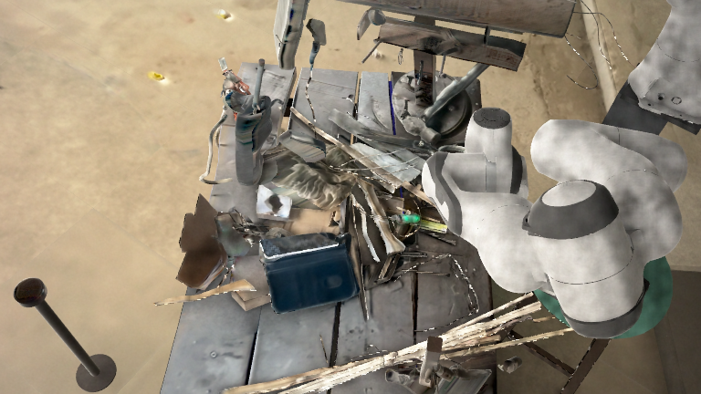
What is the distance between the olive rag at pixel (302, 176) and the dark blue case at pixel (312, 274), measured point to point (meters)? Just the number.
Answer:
0.24
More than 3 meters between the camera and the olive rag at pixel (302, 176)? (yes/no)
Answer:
No.
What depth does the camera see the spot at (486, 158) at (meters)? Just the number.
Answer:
1.21
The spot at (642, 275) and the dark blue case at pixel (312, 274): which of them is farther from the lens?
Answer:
dark blue case at pixel (312, 274)
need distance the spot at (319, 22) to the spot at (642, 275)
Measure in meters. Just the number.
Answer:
0.68
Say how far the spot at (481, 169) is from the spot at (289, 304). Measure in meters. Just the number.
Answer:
0.45
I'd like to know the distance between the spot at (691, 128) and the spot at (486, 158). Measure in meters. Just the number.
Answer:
0.73
